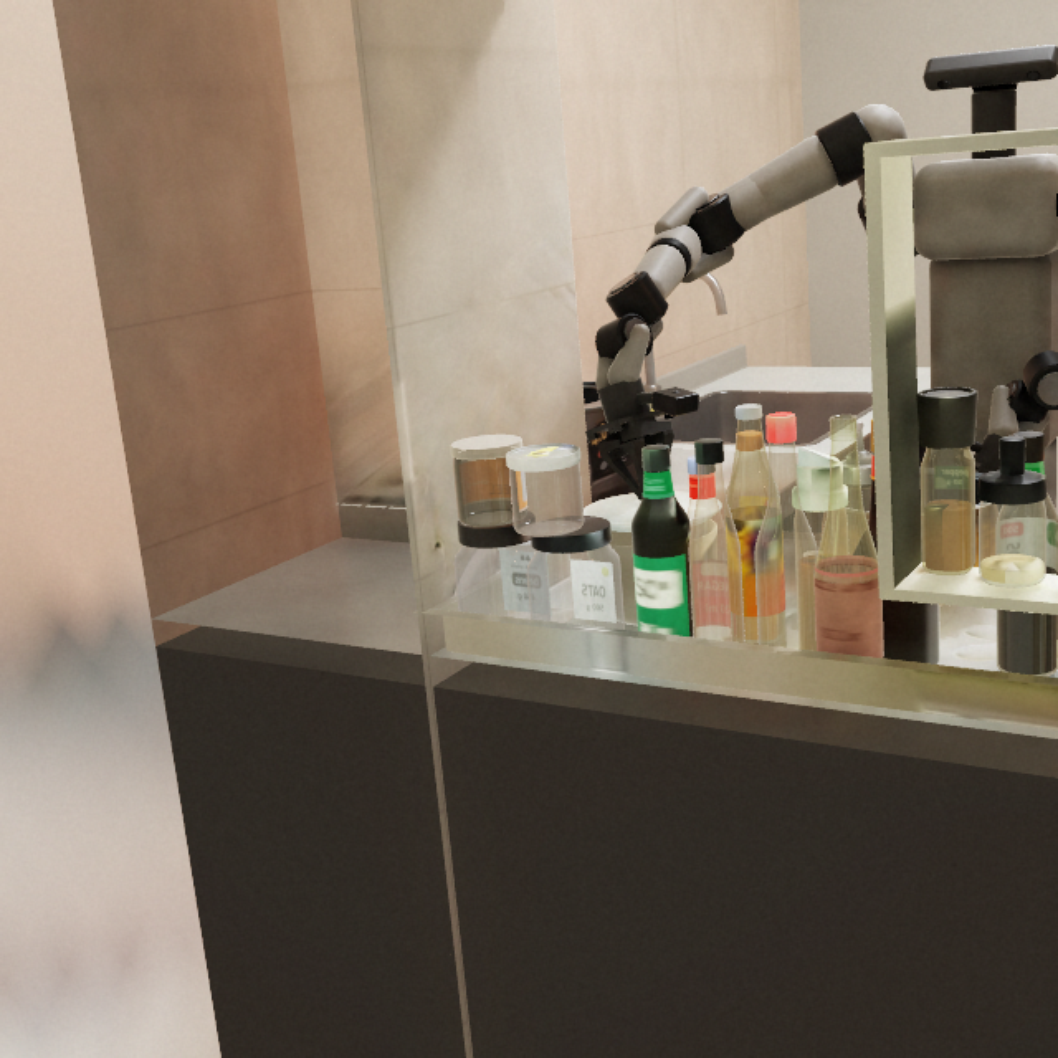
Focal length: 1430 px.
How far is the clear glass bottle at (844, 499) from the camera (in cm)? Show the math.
Actual size: about 24.6 cm
Edge pixels: (841, 415), (850, 654)
Apparent size = sqrt((850 - 841)^2 + (654 - 415)^2) = 239 px
Distance = focal length * actual size / apparent size = 1430 * 24.6 / 239 = 147.2 cm
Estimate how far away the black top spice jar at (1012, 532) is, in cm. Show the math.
Actual size: about 14.4 cm
Edge pixels: (1012, 436), (1012, 588)
Apparent size = 588 - 436 = 152 px
Distance = focal length * actual size / apparent size = 1430 * 14.4 / 152 = 135.5 cm
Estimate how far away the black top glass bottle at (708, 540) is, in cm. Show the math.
Actual size: about 5.2 cm
Edge pixels: (689, 542), (738, 539)
Apparent size = sqrt((738 - 689)^2 + (542 - 539)^2) = 49 px
Distance = focal length * actual size / apparent size = 1430 * 5.2 / 49 = 151.8 cm
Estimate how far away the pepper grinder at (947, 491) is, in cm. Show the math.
Actual size: about 18.5 cm
Edge pixels: (947, 386), (947, 574)
Apparent size = 574 - 386 = 188 px
Distance = focal length * actual size / apparent size = 1430 * 18.5 / 188 = 140.7 cm
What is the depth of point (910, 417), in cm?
141.6
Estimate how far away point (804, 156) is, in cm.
200.3
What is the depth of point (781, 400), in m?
3.26
